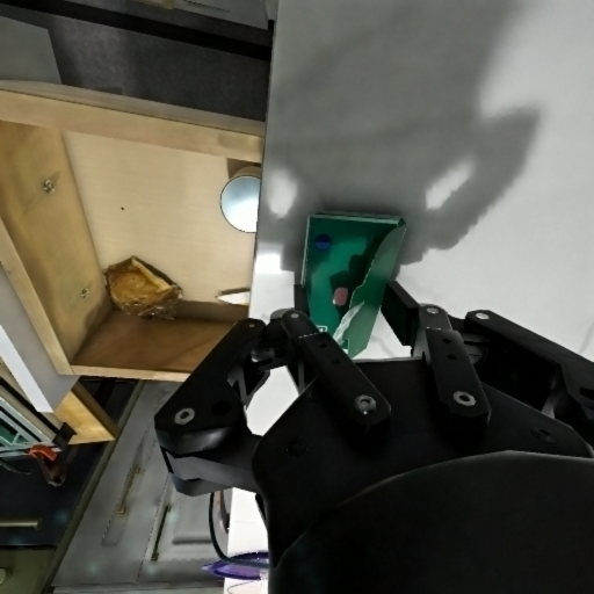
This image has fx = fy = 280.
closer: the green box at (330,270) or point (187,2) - The green box at (330,270)
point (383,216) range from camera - 0.143 meters
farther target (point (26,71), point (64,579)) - Point (64,579)
